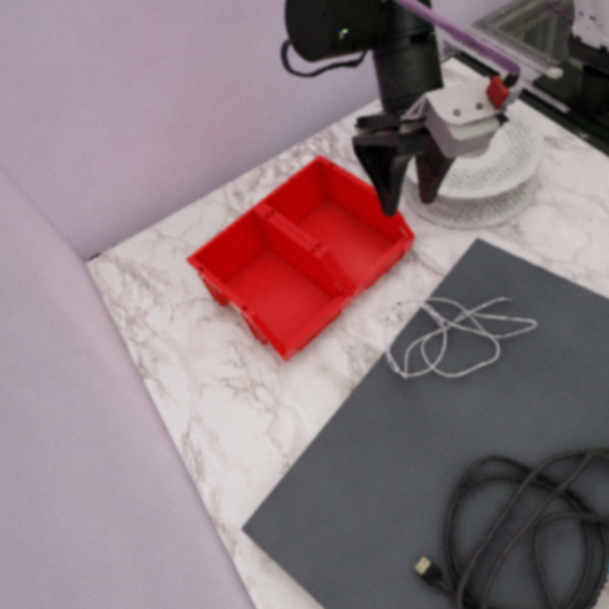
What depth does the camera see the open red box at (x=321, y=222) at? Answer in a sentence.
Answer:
Seen from the camera, the open red box at (x=321, y=222) lies at a depth of 0.814 metres.
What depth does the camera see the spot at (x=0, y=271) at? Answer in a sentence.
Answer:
Seen from the camera, the spot at (x=0, y=271) lies at a depth of 0.465 metres.
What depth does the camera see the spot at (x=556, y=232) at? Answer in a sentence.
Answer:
Seen from the camera, the spot at (x=556, y=232) lies at a depth of 0.719 metres.
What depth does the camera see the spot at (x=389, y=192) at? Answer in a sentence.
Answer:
Seen from the camera, the spot at (x=389, y=192) lies at a depth of 0.534 metres.
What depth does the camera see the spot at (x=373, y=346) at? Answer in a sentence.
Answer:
Seen from the camera, the spot at (x=373, y=346) lies at a depth of 0.687 metres.
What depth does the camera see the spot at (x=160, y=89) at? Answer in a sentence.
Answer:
Seen from the camera, the spot at (x=160, y=89) lies at a depth of 0.783 metres.
